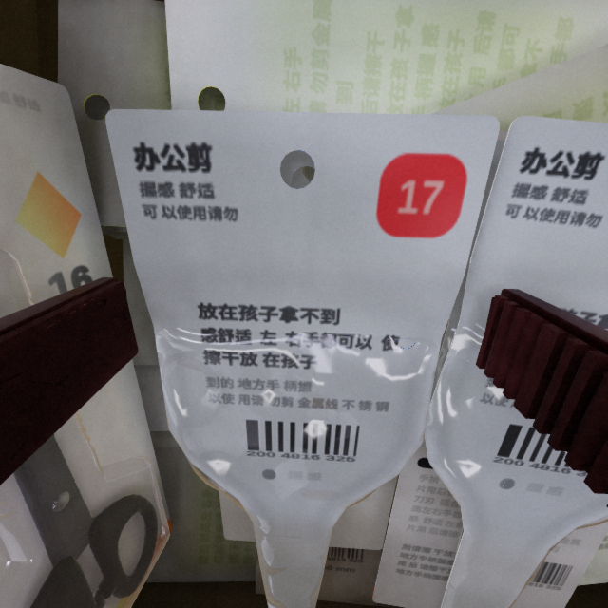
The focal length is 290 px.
est. distance the surface at <496, 264> to the surface at <105, 328> - 0.10 m.
est. distance the surface at <273, 85> to the surface at <481, 188> - 0.07 m.
est. distance the surface at <117, 170> to the surface at <241, 86> - 0.05 m.
which farther the surface at <241, 86> vs the surface at <105, 328> - The surface at <241, 86>.
the surface at <496, 264> observed depth - 0.08 m.
measured depth of the surface at <117, 170> - 0.07 m.
depth of the surface at <481, 188> - 0.07 m.
distance from camera to the surface at <273, 85> - 0.10 m.
